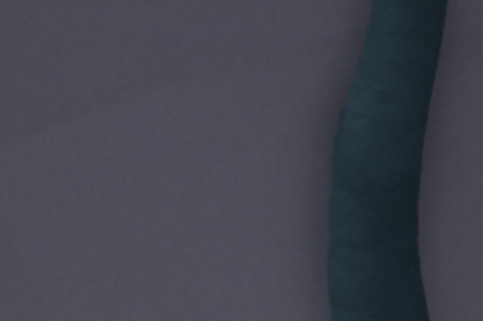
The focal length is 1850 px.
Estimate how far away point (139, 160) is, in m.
0.460
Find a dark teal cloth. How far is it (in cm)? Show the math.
Location: (366, 259)
Endpoints: (331, 155), (421, 159)
Size in the image = √((421 - 331)² + (159 - 155)²) = 90 px
Actual size ≈ 2.2 cm
Distance = focal length × actual size / size in the image = 1850 × 2.2 / 90 = 45.2 cm
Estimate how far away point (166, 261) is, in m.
0.506
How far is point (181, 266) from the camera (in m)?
0.507
